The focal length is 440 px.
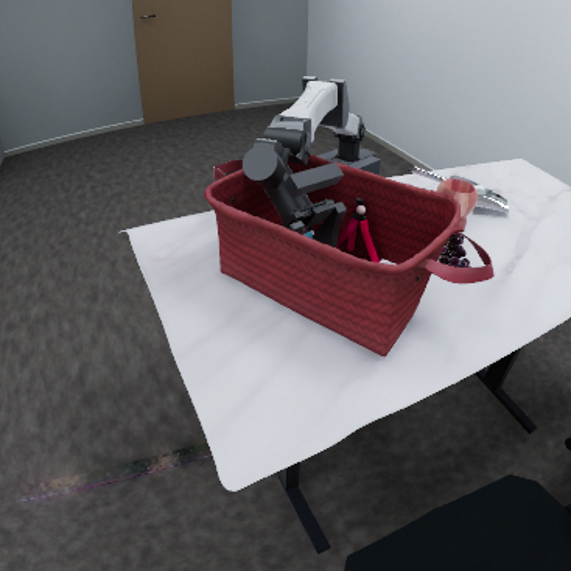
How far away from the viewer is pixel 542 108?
185.7 centimetres

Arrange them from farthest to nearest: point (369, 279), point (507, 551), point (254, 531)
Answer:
point (254, 531) → point (507, 551) → point (369, 279)

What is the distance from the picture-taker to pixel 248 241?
0.681m

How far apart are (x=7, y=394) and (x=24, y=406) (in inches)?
4.45

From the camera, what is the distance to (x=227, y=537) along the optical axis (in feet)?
3.484

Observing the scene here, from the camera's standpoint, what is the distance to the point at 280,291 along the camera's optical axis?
2.322 feet

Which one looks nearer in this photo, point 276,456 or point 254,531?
point 276,456

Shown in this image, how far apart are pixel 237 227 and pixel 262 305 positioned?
143 mm

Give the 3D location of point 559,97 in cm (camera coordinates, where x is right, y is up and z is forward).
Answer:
(136.6, 93.2, 173.5)

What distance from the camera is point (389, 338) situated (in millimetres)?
615

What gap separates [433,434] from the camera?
131.7 cm

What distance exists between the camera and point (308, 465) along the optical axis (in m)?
1.246

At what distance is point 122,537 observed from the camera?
3.401 ft

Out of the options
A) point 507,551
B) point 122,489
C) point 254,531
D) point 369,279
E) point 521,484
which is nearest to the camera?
point 369,279

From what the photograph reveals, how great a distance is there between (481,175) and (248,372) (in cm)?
96.6

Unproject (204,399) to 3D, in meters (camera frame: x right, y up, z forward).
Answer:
(-0.112, -0.157, 0.584)

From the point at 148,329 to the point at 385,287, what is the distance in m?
1.343

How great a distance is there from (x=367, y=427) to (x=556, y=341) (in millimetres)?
959

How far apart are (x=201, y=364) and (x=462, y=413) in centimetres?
109.5

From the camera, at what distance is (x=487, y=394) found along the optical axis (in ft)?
4.699

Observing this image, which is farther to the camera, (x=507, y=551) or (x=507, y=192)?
(x=507, y=192)

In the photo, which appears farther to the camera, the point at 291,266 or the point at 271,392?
the point at 291,266

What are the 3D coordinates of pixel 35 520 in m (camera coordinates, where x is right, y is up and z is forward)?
(-0.757, -0.714, 1.037)
